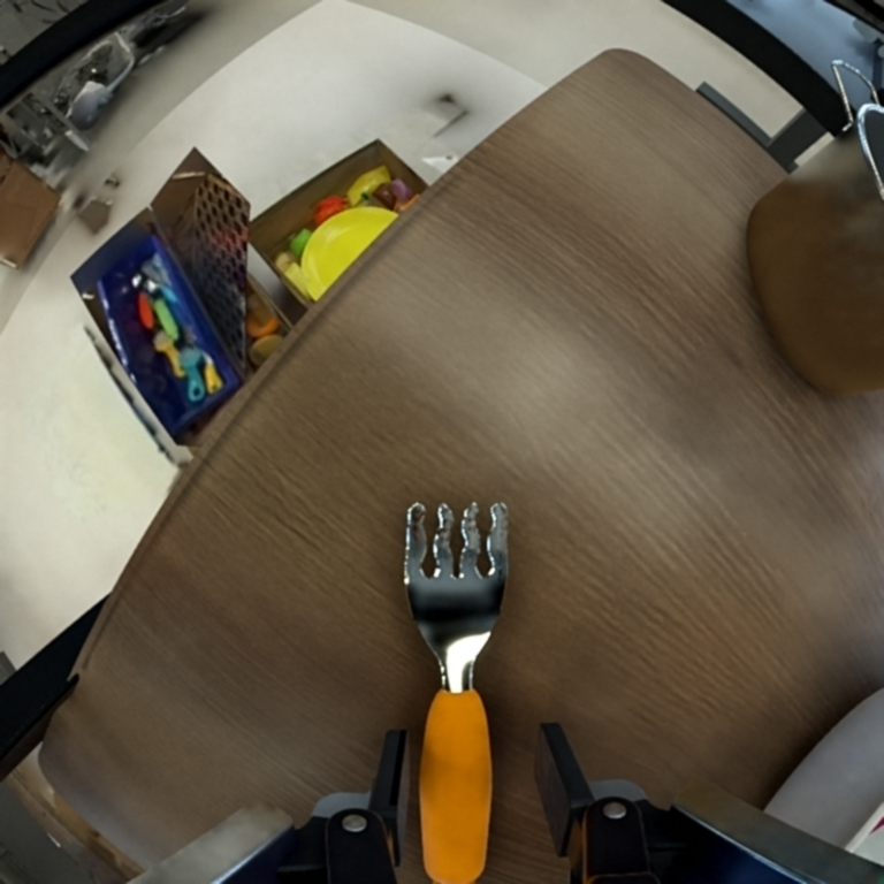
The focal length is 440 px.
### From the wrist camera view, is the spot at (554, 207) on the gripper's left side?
No.

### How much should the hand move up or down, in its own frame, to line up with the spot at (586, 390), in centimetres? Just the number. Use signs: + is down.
-10.5

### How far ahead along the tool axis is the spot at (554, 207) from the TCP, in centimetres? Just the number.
0.9

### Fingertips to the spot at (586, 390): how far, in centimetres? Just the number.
11.0

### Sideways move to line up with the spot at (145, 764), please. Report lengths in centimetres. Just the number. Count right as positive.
-12.5

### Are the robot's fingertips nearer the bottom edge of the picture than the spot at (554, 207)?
Yes.

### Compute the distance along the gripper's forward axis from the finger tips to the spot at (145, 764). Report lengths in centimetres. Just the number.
0.5

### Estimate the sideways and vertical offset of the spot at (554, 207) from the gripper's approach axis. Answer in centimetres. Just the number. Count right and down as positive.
(2.6, -16.5)

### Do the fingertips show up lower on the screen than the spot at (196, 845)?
No.

